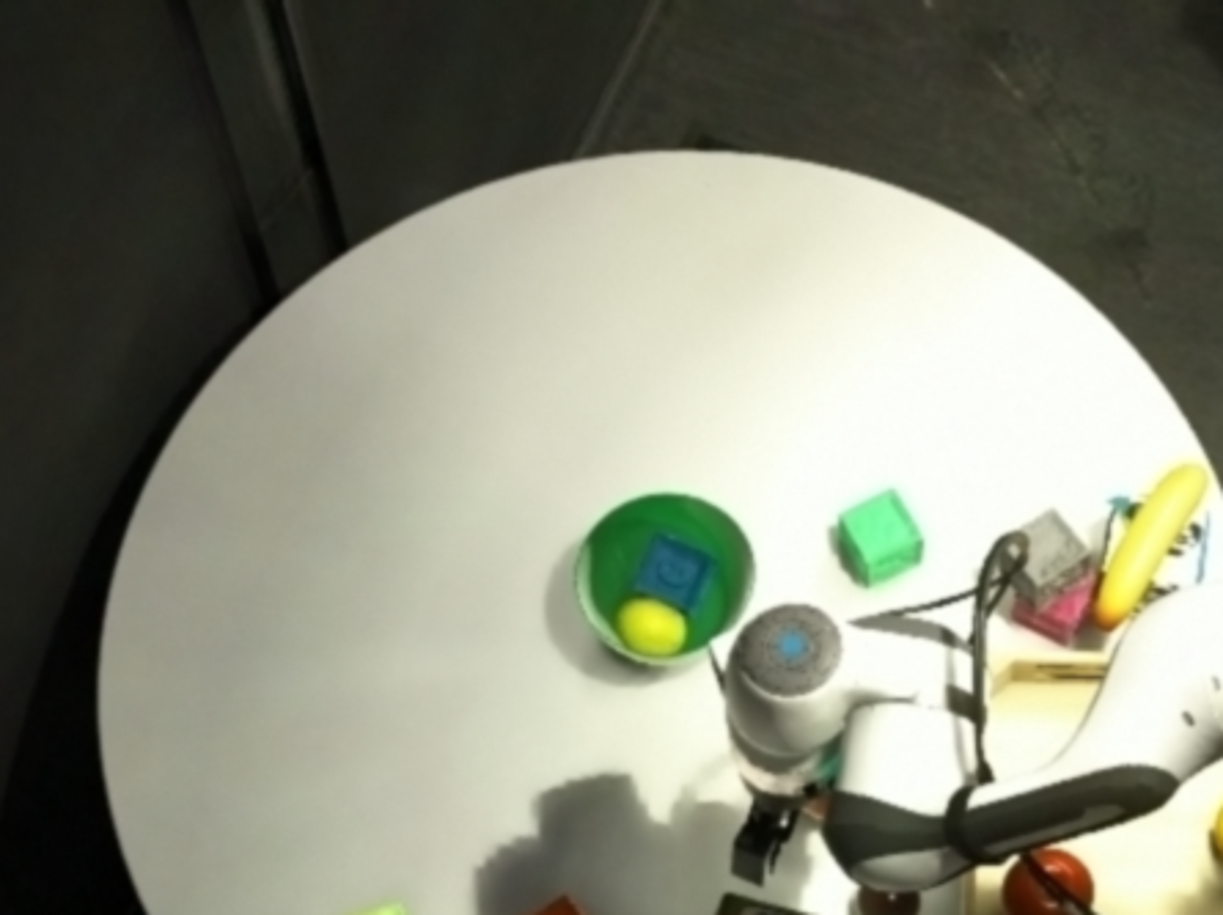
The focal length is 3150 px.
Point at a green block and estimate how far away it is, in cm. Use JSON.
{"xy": [869, 528], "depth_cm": 269.3}
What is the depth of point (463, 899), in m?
2.65
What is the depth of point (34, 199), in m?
2.53
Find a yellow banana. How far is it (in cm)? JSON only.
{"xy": [1139, 542], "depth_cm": 260.2}
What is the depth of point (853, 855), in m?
2.12
